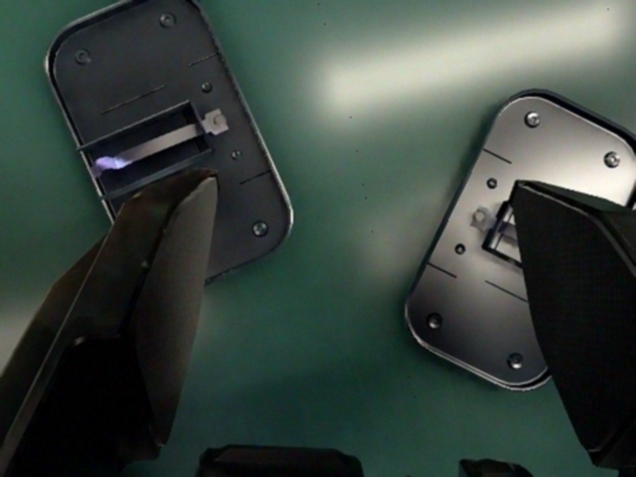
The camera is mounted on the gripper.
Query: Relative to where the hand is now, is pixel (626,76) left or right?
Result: Hmm, right.
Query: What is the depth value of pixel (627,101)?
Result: I'd say 0.128 m.
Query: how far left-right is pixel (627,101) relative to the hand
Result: 0.066 m to the right, roughly.
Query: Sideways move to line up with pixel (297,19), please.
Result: From here, 0.017 m to the left.
